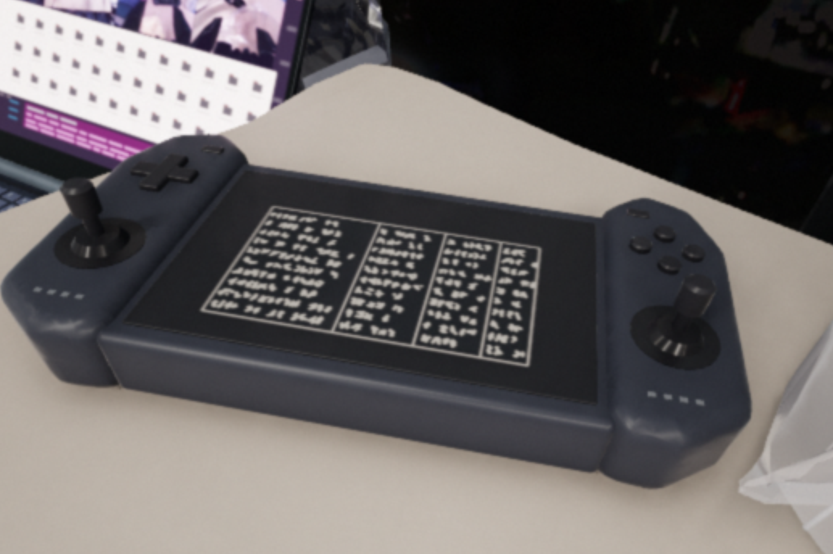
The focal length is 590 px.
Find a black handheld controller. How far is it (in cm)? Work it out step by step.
Pixel: (195, 269)
Endpoints: (47, 234), (744, 361)
Size in pixels = √((744 − 47)² + (361 − 234)²) = 708 px
Physical size ≈ 20.5 cm
Distance = focal length × physical size / size in pixels = 590 × 20.5 / 708 = 17.1 cm
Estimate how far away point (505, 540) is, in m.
0.149
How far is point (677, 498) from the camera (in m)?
0.161
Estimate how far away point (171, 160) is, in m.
0.206
